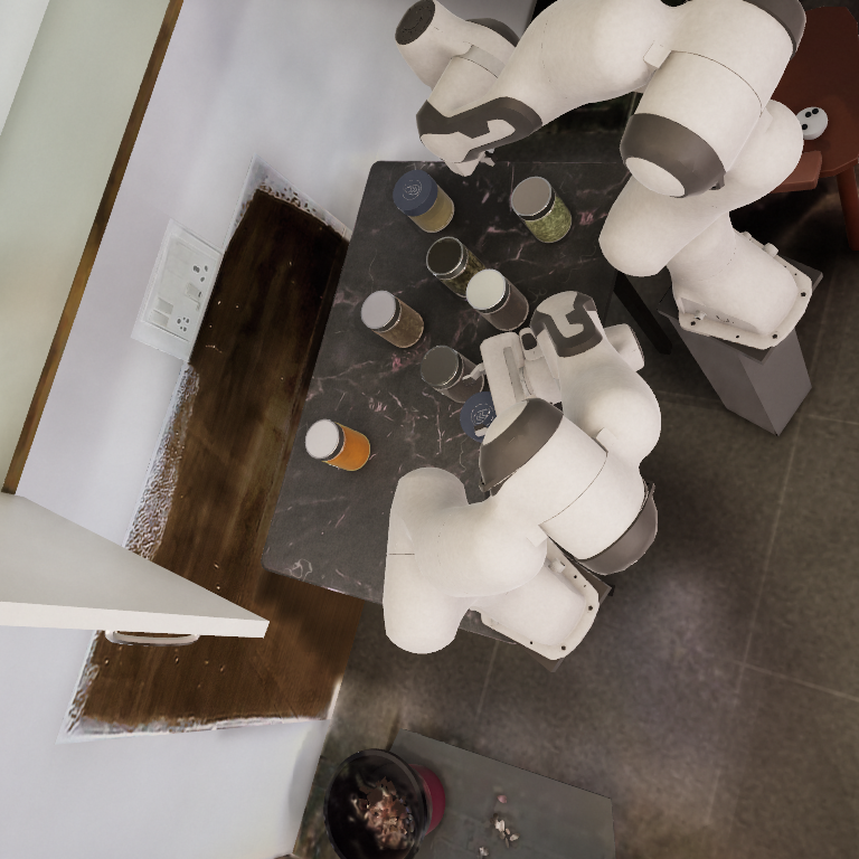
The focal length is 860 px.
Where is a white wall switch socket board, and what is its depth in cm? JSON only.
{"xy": [183, 275], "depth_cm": 168.3}
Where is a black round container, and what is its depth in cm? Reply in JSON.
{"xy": [356, 820], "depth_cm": 216.6}
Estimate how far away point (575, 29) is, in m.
0.849
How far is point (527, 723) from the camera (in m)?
2.165
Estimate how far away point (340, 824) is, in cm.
212.6
